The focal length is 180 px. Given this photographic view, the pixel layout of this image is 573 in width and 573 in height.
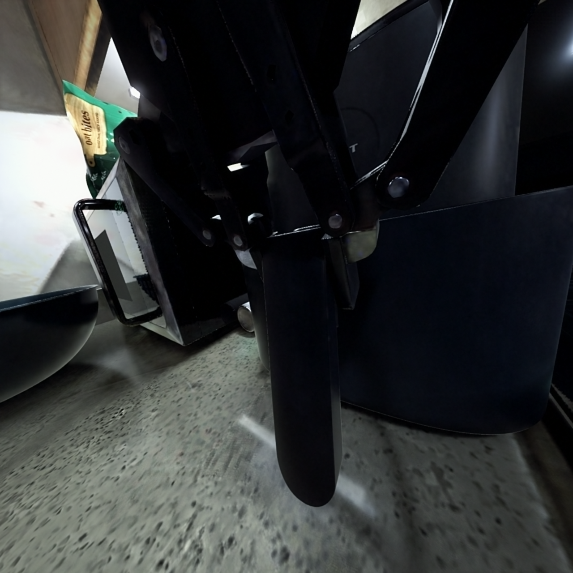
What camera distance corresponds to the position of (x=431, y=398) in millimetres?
115

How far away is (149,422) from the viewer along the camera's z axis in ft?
0.582

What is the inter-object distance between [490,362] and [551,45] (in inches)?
12.85

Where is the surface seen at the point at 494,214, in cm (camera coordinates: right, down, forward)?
(9.5, -3.3, 8.2)

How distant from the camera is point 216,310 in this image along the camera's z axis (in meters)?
0.311

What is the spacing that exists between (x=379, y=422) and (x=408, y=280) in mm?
119

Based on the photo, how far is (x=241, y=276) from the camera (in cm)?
35.2

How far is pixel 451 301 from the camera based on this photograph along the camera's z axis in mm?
96

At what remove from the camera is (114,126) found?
361 mm

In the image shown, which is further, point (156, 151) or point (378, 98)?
point (378, 98)

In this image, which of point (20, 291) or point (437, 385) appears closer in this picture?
point (437, 385)

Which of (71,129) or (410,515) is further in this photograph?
(71,129)

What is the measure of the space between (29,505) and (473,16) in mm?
308

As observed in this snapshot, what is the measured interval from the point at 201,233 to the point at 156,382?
24.5 cm

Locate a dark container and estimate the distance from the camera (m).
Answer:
[412, 330], 0.108 m

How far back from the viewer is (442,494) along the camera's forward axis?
101 millimetres

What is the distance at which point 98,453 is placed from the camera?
0.155 metres

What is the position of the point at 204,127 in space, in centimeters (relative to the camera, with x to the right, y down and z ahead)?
(-2.5, -4.9, 5.6)
